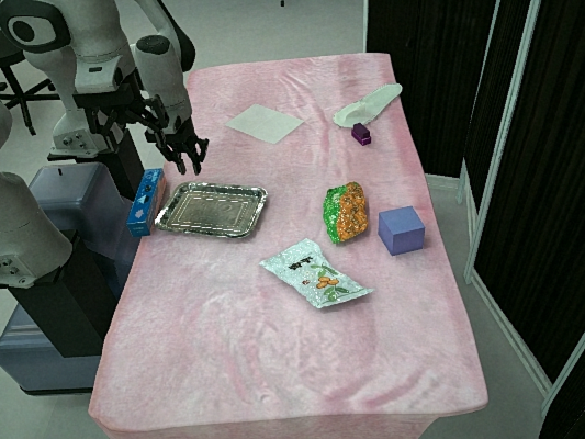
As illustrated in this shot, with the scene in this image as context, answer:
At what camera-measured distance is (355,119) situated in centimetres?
145.4

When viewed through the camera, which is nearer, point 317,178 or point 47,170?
point 317,178

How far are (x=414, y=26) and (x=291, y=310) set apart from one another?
1.295 metres

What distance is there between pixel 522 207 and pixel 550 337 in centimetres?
39.5

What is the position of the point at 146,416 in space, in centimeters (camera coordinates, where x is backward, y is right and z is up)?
(-85.0, -26.0, -35.1)

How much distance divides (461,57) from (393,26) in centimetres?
28.4

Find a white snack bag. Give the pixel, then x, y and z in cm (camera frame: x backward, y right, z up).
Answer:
[311, 281], at (-99.2, 3.9, -12.9)

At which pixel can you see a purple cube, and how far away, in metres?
(400, 237), 1.028 metres

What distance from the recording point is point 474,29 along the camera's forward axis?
171.6 cm

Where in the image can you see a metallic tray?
(225, 215)

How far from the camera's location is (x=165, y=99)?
1049 mm

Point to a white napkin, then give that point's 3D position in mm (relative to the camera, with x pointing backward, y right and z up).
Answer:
(268, 120), at (-1522, -77, 317)

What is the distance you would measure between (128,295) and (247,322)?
284 millimetres

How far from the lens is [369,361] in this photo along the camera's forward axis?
0.885 m

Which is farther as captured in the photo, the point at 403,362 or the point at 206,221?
the point at 206,221

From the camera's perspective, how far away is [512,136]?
1.373 meters

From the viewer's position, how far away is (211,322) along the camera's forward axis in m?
0.983

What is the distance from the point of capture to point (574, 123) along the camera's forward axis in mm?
1112

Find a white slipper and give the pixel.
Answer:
(361,112)

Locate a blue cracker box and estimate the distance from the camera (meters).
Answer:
(150, 191), 1.236 meters

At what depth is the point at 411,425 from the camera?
2.766 ft

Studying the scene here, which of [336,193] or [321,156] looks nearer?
[336,193]

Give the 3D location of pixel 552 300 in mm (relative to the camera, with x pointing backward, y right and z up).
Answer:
(-1354, 745, -231)
